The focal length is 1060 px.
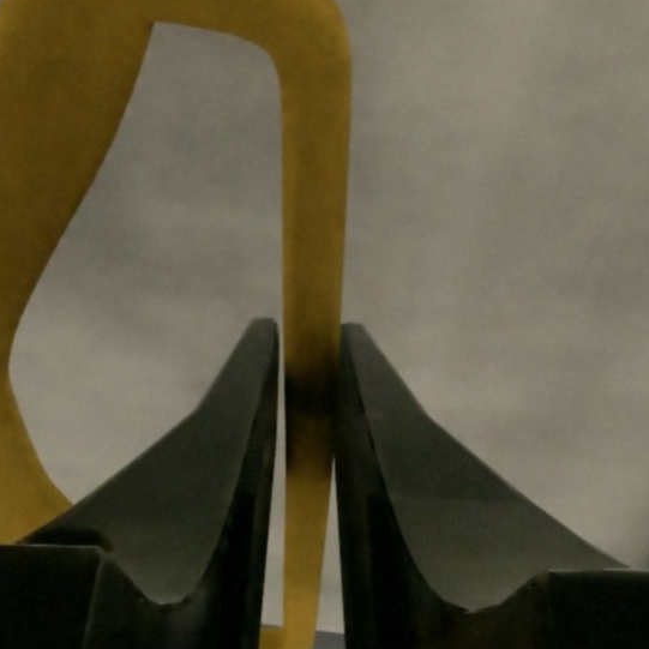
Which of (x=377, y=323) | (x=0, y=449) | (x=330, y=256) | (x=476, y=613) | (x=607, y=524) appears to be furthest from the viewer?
(x=607, y=524)

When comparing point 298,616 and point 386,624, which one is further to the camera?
point 298,616

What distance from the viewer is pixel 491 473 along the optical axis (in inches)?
3.73

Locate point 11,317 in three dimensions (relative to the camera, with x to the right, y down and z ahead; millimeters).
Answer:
(-35, -1, 119)

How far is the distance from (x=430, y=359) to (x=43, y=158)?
15.4 cm

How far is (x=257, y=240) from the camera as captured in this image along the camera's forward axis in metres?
0.210

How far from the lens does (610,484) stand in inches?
11.15

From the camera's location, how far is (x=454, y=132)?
181 millimetres

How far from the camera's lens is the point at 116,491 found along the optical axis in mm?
88

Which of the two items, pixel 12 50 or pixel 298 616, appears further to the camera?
pixel 298 616

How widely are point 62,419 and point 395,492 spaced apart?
20.3 centimetres

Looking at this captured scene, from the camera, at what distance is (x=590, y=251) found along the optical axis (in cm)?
20.4

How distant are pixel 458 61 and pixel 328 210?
0.078 m

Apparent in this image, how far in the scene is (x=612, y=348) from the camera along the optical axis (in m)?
0.231

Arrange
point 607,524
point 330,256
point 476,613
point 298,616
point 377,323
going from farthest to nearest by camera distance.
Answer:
point 607,524
point 377,323
point 298,616
point 330,256
point 476,613

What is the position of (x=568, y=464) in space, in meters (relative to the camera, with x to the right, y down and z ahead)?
(0.062, 0.036, 0.276)

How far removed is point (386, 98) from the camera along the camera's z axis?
176 millimetres

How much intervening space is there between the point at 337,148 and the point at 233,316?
141 millimetres

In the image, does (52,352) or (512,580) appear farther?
(52,352)

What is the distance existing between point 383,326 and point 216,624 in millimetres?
154

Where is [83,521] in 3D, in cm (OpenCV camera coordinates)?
(-1.8, 1.5, 8.1)

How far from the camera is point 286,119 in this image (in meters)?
0.091

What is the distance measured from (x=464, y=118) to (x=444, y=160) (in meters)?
0.011
